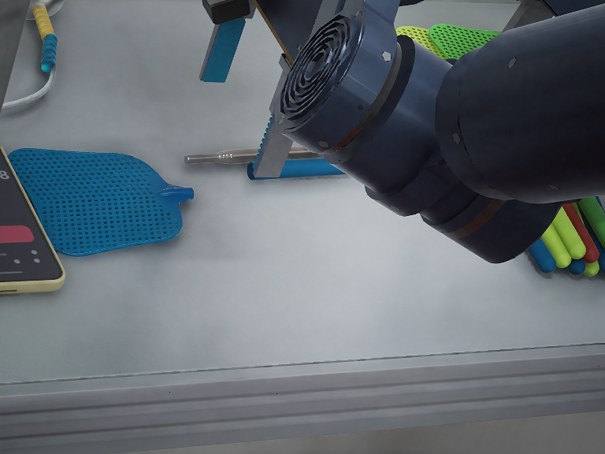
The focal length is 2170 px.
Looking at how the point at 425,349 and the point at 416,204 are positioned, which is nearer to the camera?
the point at 416,204

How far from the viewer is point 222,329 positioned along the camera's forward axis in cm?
131.7

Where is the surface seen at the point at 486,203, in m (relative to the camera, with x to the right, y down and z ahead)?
(0.090, -0.011, 1.066)

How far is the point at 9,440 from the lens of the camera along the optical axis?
48.79 inches

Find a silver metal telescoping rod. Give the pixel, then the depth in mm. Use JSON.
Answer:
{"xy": [231, 158], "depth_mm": 1453}

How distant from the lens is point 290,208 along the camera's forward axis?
1.440 metres

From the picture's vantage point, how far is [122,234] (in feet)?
4.444

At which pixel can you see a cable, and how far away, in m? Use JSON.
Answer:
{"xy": [48, 65], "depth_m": 1.469}

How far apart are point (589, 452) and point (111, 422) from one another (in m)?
1.157

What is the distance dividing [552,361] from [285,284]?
181 mm

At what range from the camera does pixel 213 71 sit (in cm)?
140.1

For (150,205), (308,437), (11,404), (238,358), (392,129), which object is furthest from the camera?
(308,437)

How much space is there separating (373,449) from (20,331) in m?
0.953

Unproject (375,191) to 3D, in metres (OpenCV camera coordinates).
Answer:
(0.036, -0.018, 1.079)

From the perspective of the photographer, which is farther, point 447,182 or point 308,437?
point 308,437

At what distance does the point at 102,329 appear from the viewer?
4.204 feet

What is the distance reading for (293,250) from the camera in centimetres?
140.3

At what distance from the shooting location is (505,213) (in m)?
1.070

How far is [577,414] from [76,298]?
107.6 cm
